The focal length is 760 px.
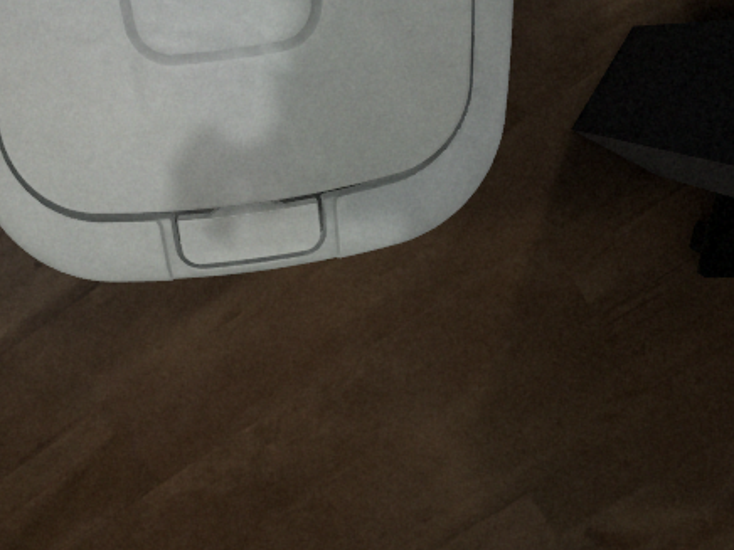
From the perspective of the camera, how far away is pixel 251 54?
405 millimetres

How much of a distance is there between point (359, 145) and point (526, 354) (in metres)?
0.773

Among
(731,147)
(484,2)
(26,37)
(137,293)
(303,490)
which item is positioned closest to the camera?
(26,37)

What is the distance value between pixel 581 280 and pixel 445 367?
0.738ft

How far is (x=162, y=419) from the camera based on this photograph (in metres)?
1.077

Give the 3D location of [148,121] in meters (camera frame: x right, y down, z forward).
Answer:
(-0.119, -0.083, 0.405)

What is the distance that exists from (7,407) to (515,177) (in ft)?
2.581

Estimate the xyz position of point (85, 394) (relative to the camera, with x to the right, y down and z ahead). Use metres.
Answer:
(-0.409, 0.173, 1.046)

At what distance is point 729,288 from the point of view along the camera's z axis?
1.165 m

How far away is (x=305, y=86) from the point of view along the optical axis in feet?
1.359

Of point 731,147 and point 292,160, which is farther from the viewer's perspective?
point 731,147

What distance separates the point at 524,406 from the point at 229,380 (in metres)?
0.442

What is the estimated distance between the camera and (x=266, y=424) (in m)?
1.107

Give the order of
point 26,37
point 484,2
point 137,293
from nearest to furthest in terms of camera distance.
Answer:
point 26,37
point 484,2
point 137,293

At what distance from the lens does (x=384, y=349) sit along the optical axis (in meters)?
1.104

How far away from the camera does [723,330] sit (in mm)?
1184

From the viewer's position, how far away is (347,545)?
1189 millimetres

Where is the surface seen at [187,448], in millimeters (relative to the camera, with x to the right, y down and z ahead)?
(-268, 260, 1096)

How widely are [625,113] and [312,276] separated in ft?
1.414

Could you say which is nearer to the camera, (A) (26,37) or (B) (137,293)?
(A) (26,37)

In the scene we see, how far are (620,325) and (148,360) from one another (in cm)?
68.2

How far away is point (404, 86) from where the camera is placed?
0.425m
